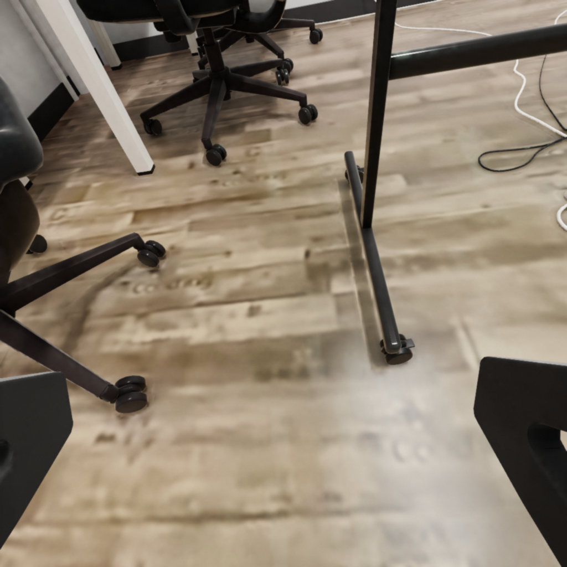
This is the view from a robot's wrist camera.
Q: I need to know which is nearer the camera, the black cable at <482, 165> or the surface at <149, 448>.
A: The surface at <149, 448>.
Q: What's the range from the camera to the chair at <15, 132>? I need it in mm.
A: 430 mm.
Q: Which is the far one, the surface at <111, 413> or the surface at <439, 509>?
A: The surface at <111, 413>.
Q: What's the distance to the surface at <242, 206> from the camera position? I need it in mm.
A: 927 mm.
